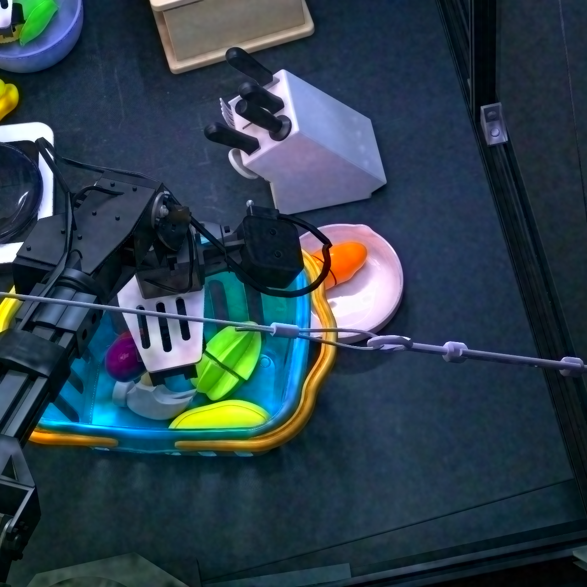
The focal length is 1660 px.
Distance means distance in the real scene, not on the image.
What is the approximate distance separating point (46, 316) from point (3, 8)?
1.843 feet

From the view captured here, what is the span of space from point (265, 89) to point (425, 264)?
0.227 m

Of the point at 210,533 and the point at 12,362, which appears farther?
the point at 210,533

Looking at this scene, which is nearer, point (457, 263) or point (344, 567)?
point (344, 567)

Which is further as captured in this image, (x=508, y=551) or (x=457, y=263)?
(x=457, y=263)

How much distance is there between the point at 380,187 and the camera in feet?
5.093

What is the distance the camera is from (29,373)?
1036mm

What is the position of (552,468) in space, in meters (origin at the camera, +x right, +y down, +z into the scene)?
(0.222, 0.150, 1.427)

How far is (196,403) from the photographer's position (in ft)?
4.879

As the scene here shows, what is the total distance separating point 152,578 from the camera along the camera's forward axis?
1380mm

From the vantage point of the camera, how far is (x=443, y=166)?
158.1cm

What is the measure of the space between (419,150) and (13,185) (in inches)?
15.22

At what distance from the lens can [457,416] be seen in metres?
1.458

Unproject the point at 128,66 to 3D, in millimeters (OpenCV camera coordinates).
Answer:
(-166, -229, 1674)

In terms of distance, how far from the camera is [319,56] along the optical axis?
165.6cm

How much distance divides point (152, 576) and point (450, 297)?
372 millimetres

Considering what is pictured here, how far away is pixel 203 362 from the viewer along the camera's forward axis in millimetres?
1470

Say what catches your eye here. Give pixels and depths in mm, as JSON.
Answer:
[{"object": "toy kitchen knife", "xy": [253, 94], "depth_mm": 1430}]
